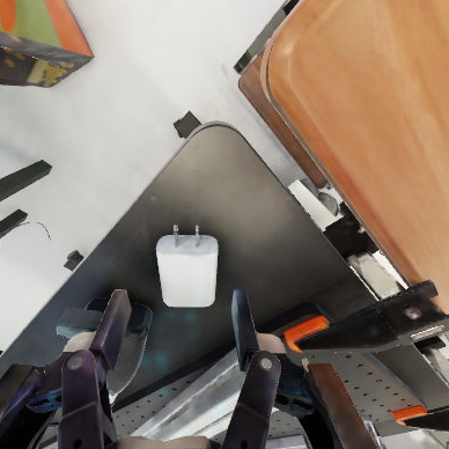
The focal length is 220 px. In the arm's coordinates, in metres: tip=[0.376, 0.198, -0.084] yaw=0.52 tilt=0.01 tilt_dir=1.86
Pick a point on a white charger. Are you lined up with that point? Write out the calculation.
White charger: pixel (179, 277)
Spot straight below the gripper: (183, 284)
Offset right in the picture ≈ -0.002 m
Offset up in the picture ≈ 0.007 m
Picture right, in the arm's axes = (cos(yaw), sin(yaw)) = (cos(0.52), sin(0.52)) = (0.868, 0.497)
Picture up, in the arm's axes = (-sin(yaw), cos(yaw)) = (-0.497, 0.868)
Move = offset right × picture right + offset up × picture up = -0.002 × (0.868, 0.497) + 0.007 × (-0.497, 0.868) = (-0.005, 0.005) m
Target = tip + move = (0.376, 0.198) + (-0.005, 0.005) = (0.371, 0.203) m
Length of the move = √((-0.005)² + 0.005²) = 0.007 m
Lined up (within 0.02 m)? 0.007 < 0.02, so yes
